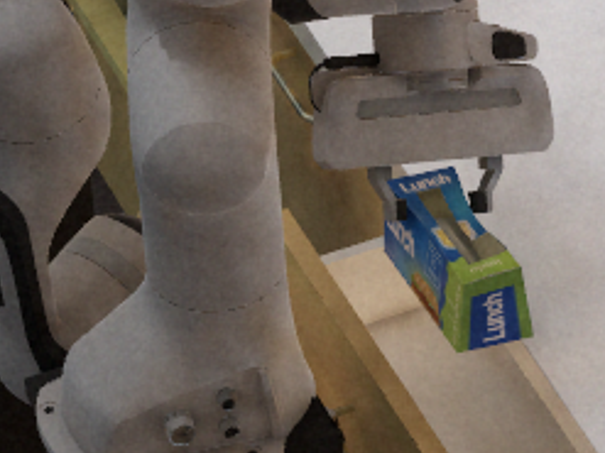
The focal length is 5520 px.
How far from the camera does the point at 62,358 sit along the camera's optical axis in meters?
4.58

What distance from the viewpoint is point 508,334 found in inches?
173.91

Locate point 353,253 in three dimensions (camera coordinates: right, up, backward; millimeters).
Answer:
(44, -23, -4702)

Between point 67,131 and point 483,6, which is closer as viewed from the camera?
point 67,131

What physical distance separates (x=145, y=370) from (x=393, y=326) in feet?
1.49

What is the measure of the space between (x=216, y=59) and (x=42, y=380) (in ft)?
1.37

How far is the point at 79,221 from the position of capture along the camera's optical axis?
4999 millimetres

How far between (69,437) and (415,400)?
1.284ft

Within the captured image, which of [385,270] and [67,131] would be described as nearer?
[67,131]

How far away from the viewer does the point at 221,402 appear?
171.18 inches

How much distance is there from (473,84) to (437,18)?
7.2 centimetres

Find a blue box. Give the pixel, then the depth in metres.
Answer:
(456, 246), 4.515 metres

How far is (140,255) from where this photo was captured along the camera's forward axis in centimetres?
462.1

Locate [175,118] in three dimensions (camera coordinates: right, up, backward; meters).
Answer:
(-0.095, 0.080, -4.128)

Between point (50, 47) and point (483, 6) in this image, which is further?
point (483, 6)

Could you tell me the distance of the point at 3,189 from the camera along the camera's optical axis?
4464 mm

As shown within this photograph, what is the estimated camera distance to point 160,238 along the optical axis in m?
4.29

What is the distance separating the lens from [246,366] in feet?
14.26
